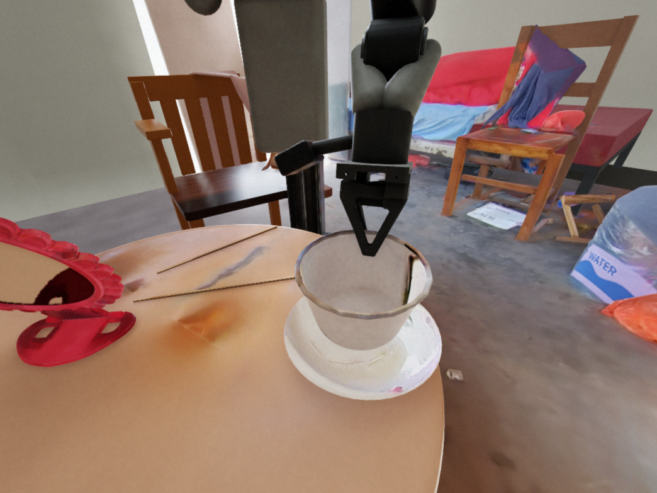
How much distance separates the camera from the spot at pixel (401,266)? The spot at pixel (401,266) has a depth from the camera of 30.7 centimetres.
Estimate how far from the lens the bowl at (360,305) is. Judging by eye, the bowl at (360,305) is 32.7 centimetres from the camera.
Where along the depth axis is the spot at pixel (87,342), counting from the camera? The spot at pixel (87,342) appears at a camera distance of 33.7 centimetres.
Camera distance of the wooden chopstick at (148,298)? The z-distance from the camera to the wooden chopstick at (148,298) is 40.7 centimetres.
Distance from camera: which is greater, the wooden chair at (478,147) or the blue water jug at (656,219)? Comparing the blue water jug at (656,219) and the wooden chair at (478,147), the more distant object is the wooden chair.
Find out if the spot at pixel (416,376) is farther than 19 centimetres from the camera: Yes
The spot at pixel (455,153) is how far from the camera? The spot at pixel (455,153) sits 164.4 centimetres from the camera.
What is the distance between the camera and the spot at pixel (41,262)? The depth of the spot at pixel (41,262) is 25.2 centimetres.
